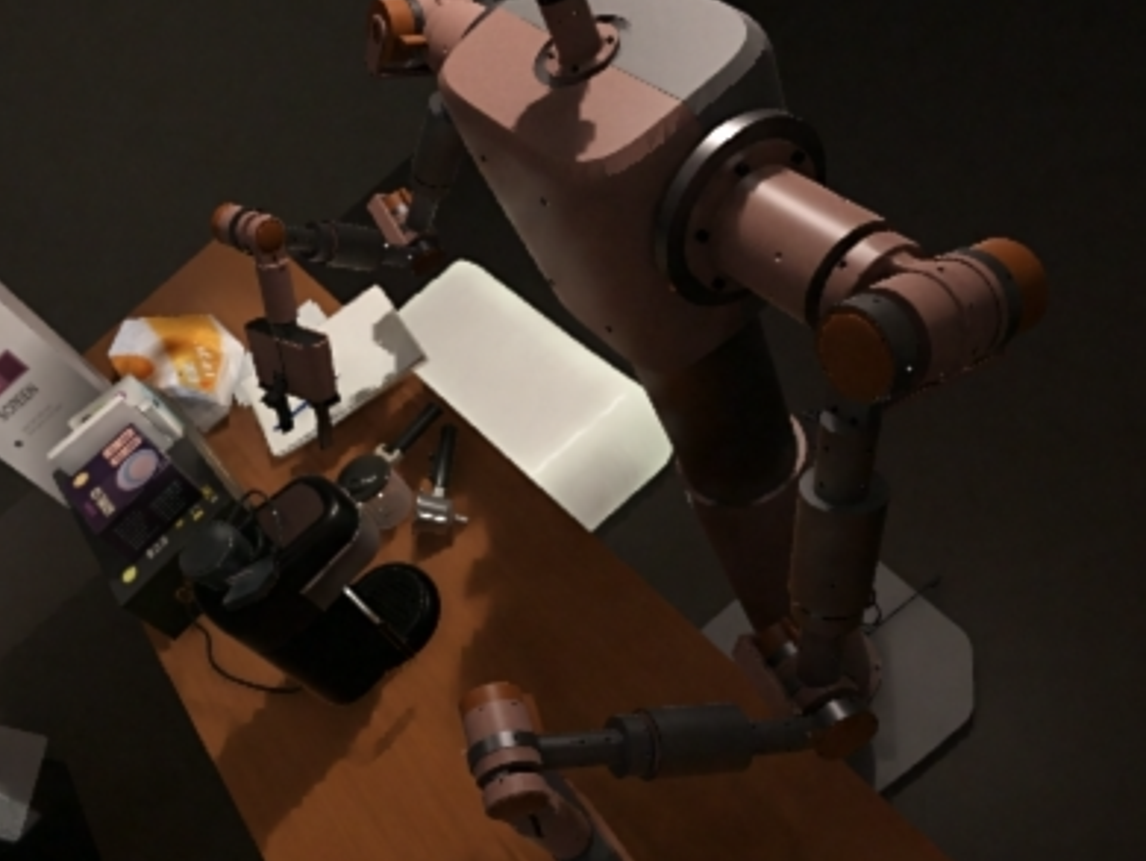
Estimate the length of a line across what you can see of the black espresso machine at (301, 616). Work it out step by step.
Real span ≈ 20.5 cm
Edges: (261, 657), (378, 541)
Span in pixels = sqrt((378 - 261)^2 + (657 - 541)^2) = 165 px
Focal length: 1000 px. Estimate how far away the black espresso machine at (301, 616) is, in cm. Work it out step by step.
Depth = focal length * real span / span in pixels = 1000 * 20.5 / 165 = 124.2 cm
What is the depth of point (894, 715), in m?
1.888
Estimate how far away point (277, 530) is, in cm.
116.9
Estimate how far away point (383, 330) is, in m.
1.719
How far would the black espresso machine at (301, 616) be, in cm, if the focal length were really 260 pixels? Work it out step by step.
Depth = focal length * real span / span in pixels = 260 * 20.5 / 165 = 32.3 cm
